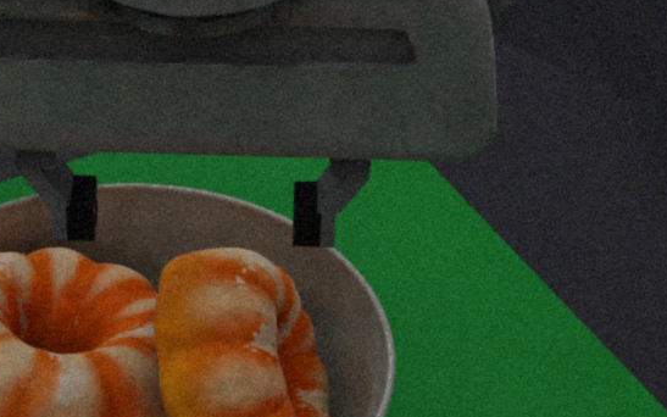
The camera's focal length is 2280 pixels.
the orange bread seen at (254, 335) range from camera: 32.0 inches
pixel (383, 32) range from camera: 28.7 inches
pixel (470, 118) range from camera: 29.5 inches
